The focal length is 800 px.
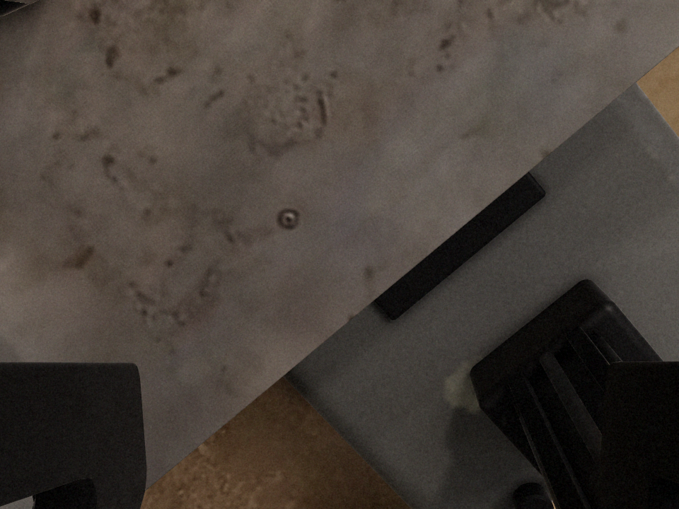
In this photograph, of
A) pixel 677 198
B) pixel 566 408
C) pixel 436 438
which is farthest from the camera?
pixel 436 438

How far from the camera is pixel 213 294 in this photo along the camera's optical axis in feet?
1.12

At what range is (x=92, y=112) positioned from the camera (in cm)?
32.6

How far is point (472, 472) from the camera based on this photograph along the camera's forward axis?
0.85 m

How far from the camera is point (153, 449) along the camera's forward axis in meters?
0.36

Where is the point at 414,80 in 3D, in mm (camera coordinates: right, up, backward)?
(30, 69, -318)

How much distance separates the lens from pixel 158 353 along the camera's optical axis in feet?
1.15

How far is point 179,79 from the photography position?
32.1 centimetres

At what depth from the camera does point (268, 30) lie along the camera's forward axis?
0.32 meters

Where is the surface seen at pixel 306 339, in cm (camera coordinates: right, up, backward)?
(-1.4, -3.7, -34.6)

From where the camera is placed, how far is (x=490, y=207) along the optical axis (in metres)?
0.77

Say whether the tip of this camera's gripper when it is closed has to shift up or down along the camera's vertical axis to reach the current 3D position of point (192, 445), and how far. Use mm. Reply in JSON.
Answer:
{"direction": "down", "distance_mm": 68}

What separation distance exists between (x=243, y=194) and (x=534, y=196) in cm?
49.3

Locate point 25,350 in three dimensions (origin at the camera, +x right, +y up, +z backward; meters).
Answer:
(-0.136, -0.042, -0.352)

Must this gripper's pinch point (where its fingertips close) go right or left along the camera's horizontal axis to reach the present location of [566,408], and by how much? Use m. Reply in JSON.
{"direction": "right", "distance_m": 0.176}

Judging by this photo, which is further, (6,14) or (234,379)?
(234,379)

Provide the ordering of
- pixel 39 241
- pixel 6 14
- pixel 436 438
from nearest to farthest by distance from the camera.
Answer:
pixel 6 14 → pixel 39 241 → pixel 436 438

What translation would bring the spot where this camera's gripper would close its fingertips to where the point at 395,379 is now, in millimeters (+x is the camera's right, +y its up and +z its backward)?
(54, -112, -741)

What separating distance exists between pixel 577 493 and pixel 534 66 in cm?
32.6

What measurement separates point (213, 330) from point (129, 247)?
0.05 meters

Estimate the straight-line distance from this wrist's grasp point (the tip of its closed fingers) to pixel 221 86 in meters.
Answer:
0.26

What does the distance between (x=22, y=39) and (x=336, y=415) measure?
23.38 inches

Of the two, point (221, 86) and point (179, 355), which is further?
point (179, 355)

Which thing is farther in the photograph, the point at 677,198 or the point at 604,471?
the point at 677,198

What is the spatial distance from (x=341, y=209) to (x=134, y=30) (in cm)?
10.8

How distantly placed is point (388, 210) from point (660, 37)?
128 millimetres

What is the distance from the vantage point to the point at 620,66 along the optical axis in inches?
12.33
